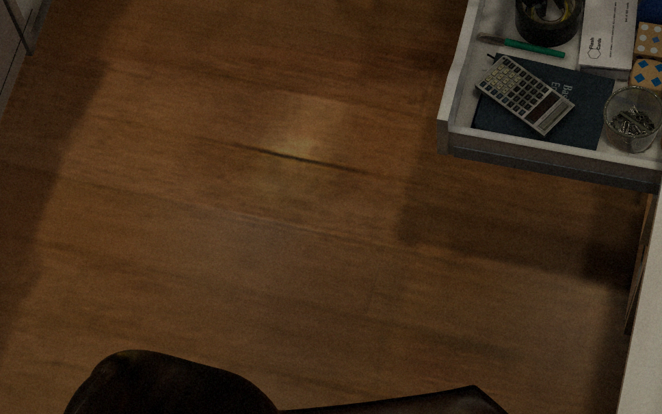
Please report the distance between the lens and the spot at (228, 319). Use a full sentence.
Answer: The camera's distance to the spot at (228, 319) comes out to 8.5ft.
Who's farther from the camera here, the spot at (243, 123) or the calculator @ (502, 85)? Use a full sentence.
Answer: In this photo, of the spot at (243, 123) and the calculator @ (502, 85), the more distant one is the spot at (243, 123).
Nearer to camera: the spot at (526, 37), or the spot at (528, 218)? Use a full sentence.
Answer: Of the spot at (526, 37) and the spot at (528, 218), nearest the camera position is the spot at (526, 37).
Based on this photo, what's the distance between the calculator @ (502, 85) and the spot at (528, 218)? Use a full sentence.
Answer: The straight-line distance between the calculator @ (502, 85) and the spot at (528, 218) is 1.8ft.
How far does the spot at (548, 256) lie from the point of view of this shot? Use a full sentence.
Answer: The range from the camera to the spot at (548, 256) is 8.5ft.
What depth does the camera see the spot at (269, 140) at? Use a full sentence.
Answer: The z-distance from the camera to the spot at (269, 140) is 9.0ft.
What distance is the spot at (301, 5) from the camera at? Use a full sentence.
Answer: Measured from the camera, the spot at (301, 5) is 9.4ft away.
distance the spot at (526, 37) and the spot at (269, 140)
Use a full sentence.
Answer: distance from the spot at (526, 37) to the spot at (269, 140) is roughly 2.2ft
